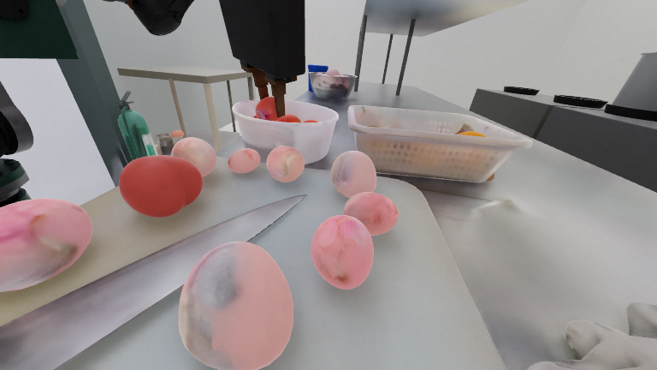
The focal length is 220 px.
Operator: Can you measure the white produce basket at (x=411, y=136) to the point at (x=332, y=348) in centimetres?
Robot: 27.3cm
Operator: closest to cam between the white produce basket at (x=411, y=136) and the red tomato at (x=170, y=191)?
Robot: The red tomato
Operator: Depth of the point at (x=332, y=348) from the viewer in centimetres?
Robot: 12.0cm
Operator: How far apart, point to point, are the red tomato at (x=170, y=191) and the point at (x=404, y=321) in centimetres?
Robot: 19.6cm
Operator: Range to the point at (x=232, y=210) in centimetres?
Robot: 21.7cm
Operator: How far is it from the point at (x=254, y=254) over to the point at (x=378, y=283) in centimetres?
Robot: 9.3cm
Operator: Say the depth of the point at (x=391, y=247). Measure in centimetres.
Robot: 19.0cm
